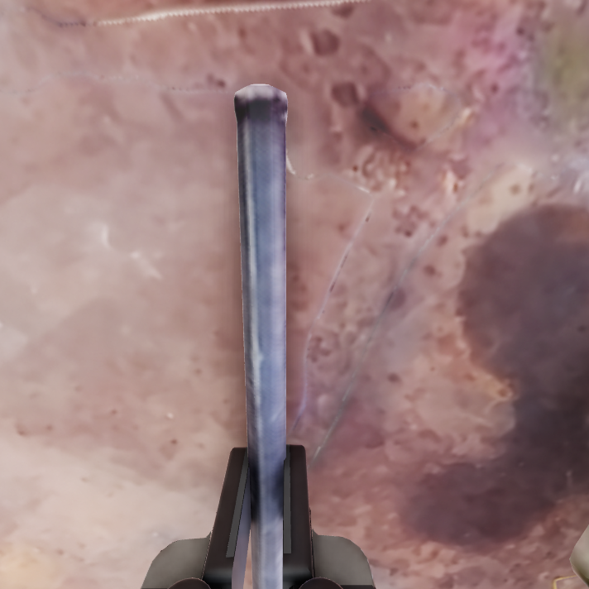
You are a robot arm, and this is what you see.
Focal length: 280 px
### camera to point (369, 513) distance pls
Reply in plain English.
The distance from the camera to point (369, 513) is 120 millimetres.

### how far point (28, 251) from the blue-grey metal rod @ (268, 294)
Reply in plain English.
Measured in 3D, the distance from point (28, 251) to the blue-grey metal rod @ (268, 294) is 89 millimetres.

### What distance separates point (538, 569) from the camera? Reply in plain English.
The camera is separated from point (538, 569) by 128 millimetres.

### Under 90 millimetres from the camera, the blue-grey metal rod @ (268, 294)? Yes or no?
Yes

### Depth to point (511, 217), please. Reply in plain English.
The camera sees point (511, 217) at a depth of 95 millimetres.

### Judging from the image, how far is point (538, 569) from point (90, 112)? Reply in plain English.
The 3D distance between point (538, 569) and point (90, 112) comes to 248 millimetres.

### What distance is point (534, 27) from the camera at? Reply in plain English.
In this image, the depth of point (534, 27) is roughly 83 millimetres.

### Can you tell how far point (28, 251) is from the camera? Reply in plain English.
From where the picture was taken, point (28, 251) is about 94 millimetres away.

